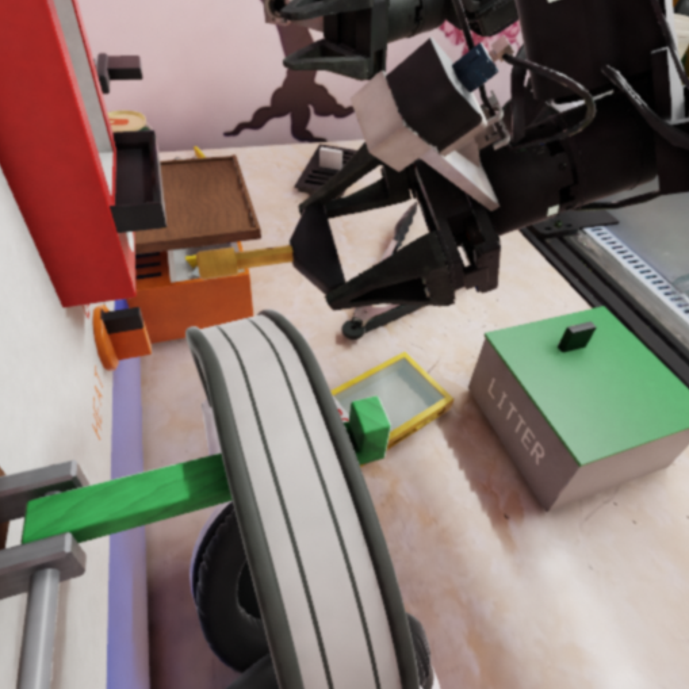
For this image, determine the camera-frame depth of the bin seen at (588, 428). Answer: 36.2 centimeters
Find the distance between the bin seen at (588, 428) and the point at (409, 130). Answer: 26.7 centimeters
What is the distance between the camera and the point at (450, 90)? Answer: 18.9 centimeters
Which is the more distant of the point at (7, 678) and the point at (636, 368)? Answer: the point at (636, 368)
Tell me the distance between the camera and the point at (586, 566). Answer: 37.2 centimeters
